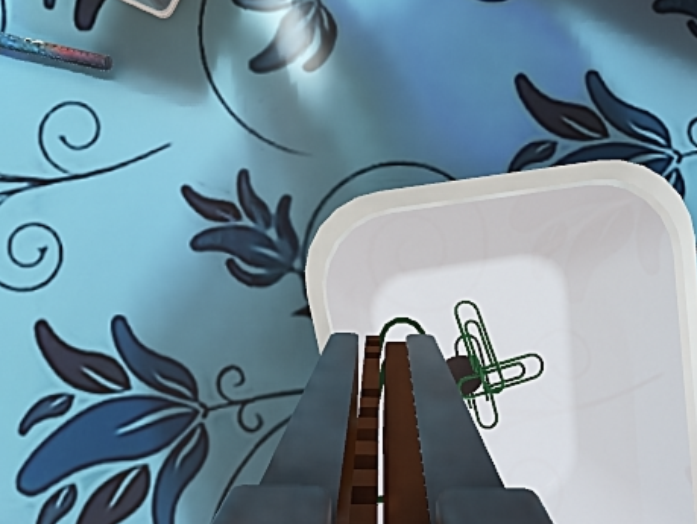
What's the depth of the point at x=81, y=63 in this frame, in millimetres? Roughly 164 millimetres
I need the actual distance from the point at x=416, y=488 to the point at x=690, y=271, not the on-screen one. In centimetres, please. Roughly 9.3 centimetres
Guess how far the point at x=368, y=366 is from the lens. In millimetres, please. Roughly 58 millimetres
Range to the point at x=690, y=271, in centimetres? Roughly 10.0 centimetres
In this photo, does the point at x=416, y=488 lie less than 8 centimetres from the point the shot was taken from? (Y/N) Y
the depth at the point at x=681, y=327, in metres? Roughly 0.101 metres
